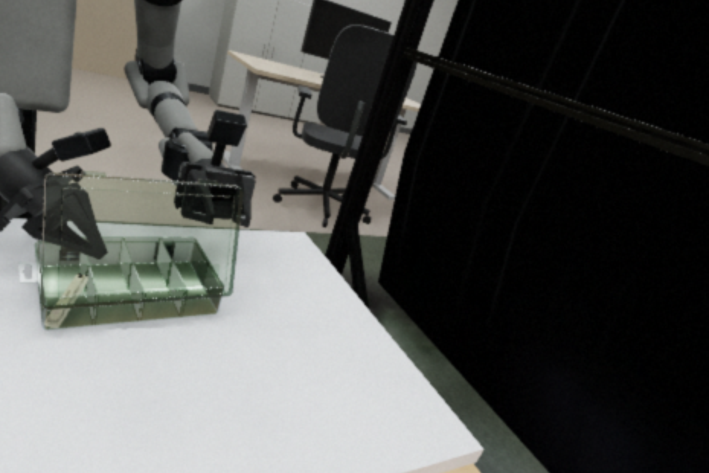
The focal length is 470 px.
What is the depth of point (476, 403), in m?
1.701
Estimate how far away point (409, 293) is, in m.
2.086
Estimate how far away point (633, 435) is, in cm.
123.0
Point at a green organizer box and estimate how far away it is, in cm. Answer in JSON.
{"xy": [93, 222], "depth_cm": 46.9}
